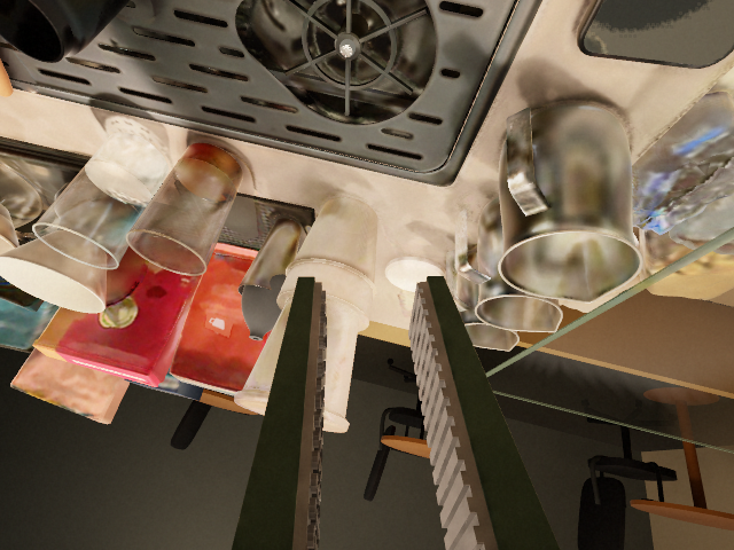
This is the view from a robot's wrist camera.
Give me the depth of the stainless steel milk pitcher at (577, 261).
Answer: The stainless steel milk pitcher at (577, 261) appears at a camera distance of 26.3 cm.
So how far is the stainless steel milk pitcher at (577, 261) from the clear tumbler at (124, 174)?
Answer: A straight line from the stainless steel milk pitcher at (577, 261) to the clear tumbler at (124, 174) would be 36.6 cm long.
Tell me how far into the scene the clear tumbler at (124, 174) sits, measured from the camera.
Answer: The camera is separated from the clear tumbler at (124, 174) by 32.1 cm.
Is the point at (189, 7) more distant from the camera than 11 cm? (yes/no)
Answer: yes
